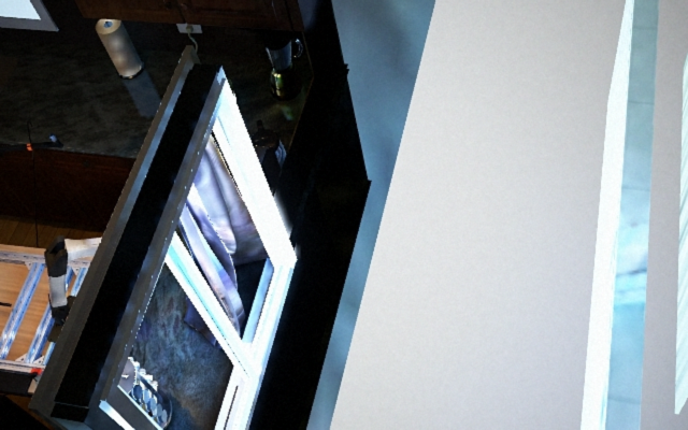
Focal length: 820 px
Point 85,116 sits 3.78 m from the camera.
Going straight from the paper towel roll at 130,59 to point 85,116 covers 0.33 m.
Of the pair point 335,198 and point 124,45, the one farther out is point 335,198.
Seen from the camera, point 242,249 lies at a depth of 3.12 m.
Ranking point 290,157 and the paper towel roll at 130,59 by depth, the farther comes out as the paper towel roll at 130,59.
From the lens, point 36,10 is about 3.91 m away.
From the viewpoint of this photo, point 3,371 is 3.14 m away.
